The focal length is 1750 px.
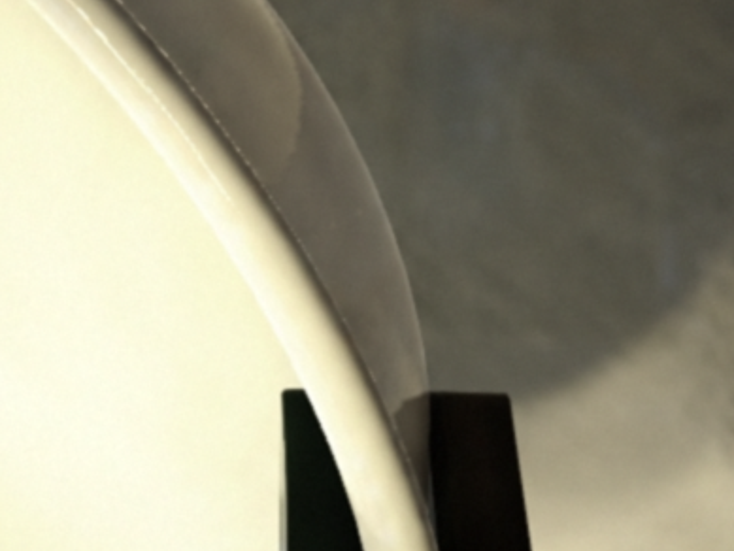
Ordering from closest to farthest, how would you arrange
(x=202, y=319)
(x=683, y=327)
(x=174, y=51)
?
(x=174, y=51), (x=202, y=319), (x=683, y=327)

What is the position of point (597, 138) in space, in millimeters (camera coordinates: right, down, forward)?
(24, -14, 185)

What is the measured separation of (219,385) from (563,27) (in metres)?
0.051

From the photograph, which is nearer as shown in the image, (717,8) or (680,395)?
(717,8)

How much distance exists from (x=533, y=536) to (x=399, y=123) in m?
0.064

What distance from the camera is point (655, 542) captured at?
0.716ft

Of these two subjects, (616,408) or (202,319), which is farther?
(616,408)

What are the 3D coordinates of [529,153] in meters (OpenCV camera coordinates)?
(0.018, -0.013, 0.191)

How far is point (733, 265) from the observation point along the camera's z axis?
18.7 cm

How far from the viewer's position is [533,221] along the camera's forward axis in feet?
0.643

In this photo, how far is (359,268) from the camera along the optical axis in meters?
0.122

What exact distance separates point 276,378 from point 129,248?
0.061ft

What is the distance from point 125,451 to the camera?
18.4cm

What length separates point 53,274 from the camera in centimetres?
17.2

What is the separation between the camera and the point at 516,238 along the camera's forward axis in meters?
0.199

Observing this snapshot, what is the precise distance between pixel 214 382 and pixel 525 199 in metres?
0.045

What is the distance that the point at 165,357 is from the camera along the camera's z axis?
0.560ft

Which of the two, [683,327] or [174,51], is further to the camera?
[683,327]

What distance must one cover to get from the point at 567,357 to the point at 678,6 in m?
0.047

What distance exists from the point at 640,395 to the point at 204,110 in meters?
0.113

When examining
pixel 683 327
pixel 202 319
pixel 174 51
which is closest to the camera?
pixel 174 51

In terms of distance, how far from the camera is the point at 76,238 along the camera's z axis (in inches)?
6.55

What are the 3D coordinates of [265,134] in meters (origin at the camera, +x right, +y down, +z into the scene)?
(-0.007, -0.009, 0.115)
